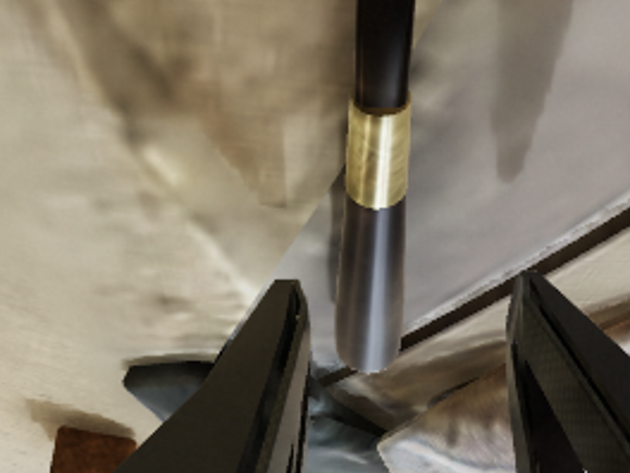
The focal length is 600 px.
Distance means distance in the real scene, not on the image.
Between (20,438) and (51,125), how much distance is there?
10.46 inches

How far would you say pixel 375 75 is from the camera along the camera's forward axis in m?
0.071

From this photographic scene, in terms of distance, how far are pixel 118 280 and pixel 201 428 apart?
0.252 ft

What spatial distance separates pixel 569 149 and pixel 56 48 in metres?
0.083

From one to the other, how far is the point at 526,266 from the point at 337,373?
73 mm

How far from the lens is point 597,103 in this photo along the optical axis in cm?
8.5

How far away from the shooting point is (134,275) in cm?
12.9

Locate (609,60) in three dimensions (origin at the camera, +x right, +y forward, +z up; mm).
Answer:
(44, 78, 25)

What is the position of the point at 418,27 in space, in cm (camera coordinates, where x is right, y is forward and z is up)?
(1.3, 7.3, 2.7)

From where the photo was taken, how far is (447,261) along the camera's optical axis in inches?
4.93

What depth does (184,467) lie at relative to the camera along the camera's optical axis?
0.185 ft

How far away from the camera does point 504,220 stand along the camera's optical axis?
11.2cm

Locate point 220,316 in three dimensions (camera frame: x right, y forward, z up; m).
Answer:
(-0.023, 0.144, -0.020)

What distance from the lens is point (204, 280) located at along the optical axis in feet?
0.424

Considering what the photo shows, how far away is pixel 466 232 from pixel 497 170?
1.9cm

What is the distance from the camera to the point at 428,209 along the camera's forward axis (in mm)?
110

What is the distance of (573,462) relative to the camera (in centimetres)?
8.6
